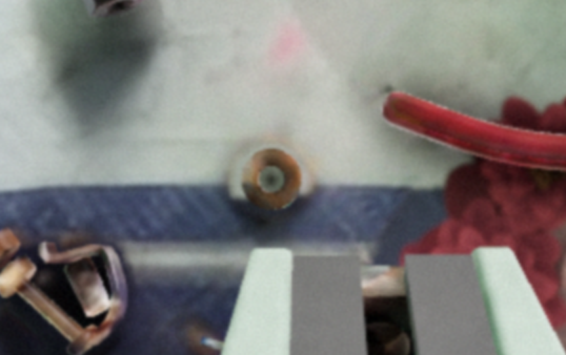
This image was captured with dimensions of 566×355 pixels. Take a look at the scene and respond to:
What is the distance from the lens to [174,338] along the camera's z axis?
0.312 meters

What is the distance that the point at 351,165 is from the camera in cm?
30.8

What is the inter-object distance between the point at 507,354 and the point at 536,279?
18.1 cm

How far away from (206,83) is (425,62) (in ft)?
0.178

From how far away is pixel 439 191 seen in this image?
30.4 cm

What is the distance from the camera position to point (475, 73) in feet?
0.998

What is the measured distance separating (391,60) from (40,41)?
89 mm

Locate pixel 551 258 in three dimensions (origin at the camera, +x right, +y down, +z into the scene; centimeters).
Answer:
(6.3, 1.9, 29.9)

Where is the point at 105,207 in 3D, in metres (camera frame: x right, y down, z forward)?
(-0.044, 0.007, 0.317)

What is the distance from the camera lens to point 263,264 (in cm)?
13.9

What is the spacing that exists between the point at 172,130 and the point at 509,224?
0.280ft

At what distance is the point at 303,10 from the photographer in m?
0.312

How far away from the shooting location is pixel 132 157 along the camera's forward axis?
317 mm

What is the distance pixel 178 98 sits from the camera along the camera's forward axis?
31.6 cm
